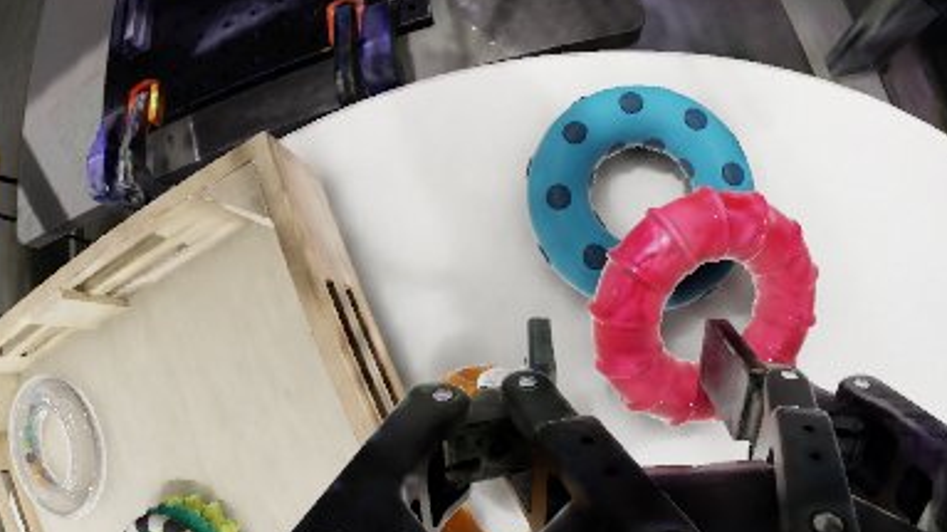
[request] What's the approach-axis offset to the clear ring at x=35, y=394 from the fingertips? Reply in plain English.
[reply] Roughly 34 mm.
[request] How much up or down, in gripper terms, separates the jaws' aim from point x=95, y=525? Reply in plain English.
[reply] That's 134 mm down, gripper frame.
[request] From the fingertips, how would one move along the gripper's axes to arrive at the red ring at x=678, y=238? Reply in plain English.
[reply] Shift 19 mm right, 28 mm up and 15 mm forward.
[request] If the jaws kept going straight ahead, would they pass within 50 mm of the blue ring at x=703, y=142? (yes/no)
[reply] no
[request] Tell the distance of the fingers tips to point x=364, y=327. Reply in plain English.
[reply] roughly 112 mm
